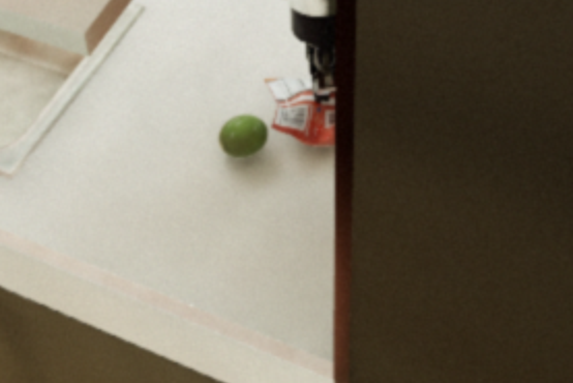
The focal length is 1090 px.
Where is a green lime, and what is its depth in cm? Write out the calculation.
Position in the image: (238, 133)
Opposite edges: (225, 154), (260, 119)
Span in the image = sqrt((260 - 225)**2 + (154 - 119)**2) = 49 px
Actual span ~ 6.3 cm
Depth = focal length * actual span / span in the image = 1090 * 6.3 / 49 = 140.1 cm
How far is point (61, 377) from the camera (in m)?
1.43
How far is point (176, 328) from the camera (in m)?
1.17
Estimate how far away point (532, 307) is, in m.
0.84
